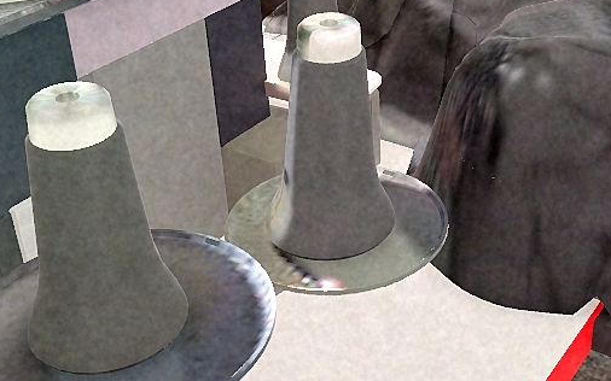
Input: Depth check: is the surface at (141, 12) in front of the dark grey cone at (82, 205) from the camera's point of view? Answer yes or no.
Output: No
Input: How much distance separates the camera from the surface at (15, 164)?
Output: Roughly 60.8 centimetres
Input: I need the actual distance from the dark grey cone at (82, 205) to the surface at (236, 367), not the on-screen one.
Output: Roughly 8.9 centimetres
Input: I'd like the distance from the camera to the surface at (354, 239).
Output: Roughly 47.7 centimetres
Input: How long would a straight line from the surface at (30, 180) to the surface at (15, 164) be?
Output: Roughly 23.8 centimetres
